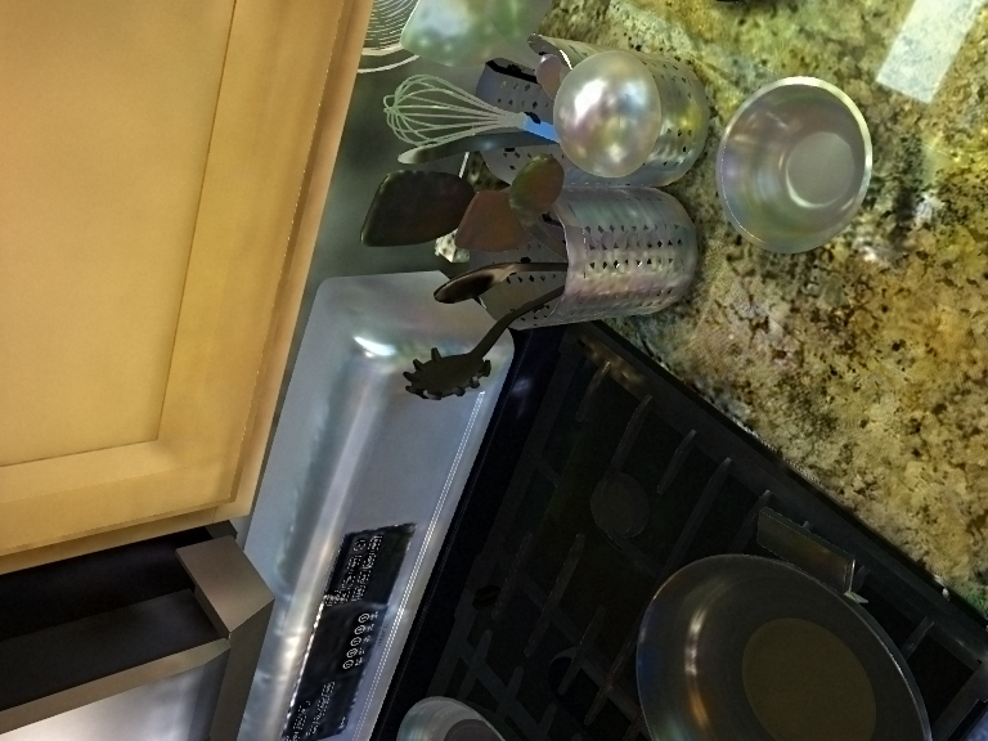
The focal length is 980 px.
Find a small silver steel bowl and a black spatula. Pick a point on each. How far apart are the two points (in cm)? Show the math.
Small silver steel bowl: pixel (789, 131), depth ≈ 81.6 cm
Black spatula: pixel (429, 200), depth ≈ 77.7 cm
Offset across the image ≈ 30.5 cm
Depth offset = 81.6 − 77.7 = 3.9 cm
Total distance = √(offset across the image² + depth offset²) = √(30.5² + 3.9²) = 30.7 cm
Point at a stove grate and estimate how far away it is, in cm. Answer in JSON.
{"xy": [531, 732], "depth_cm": 111.1}
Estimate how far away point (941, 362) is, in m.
0.754
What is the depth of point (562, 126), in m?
0.692
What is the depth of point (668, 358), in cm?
94.3
